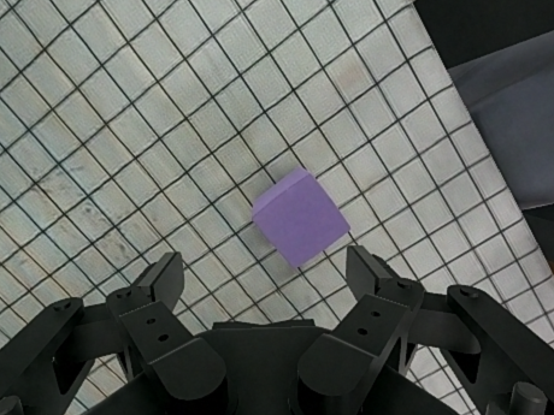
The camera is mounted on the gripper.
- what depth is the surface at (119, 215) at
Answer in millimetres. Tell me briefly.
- Looking through the camera, the surface at (119, 215) is about 323 millimetres away.
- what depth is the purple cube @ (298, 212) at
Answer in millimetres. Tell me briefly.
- Looking through the camera, the purple cube @ (298, 212) is about 263 millimetres away.
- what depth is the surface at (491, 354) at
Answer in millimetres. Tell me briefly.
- Looking through the camera, the surface at (491, 354) is about 76 millimetres away.
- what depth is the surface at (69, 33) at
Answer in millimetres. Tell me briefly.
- Looking through the camera, the surface at (69, 33) is about 273 millimetres away.
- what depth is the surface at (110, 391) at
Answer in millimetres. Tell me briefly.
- Looking through the camera, the surface at (110, 391) is about 383 millimetres away.
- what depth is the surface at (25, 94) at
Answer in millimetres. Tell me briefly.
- Looking through the camera, the surface at (25, 94) is about 284 millimetres away.
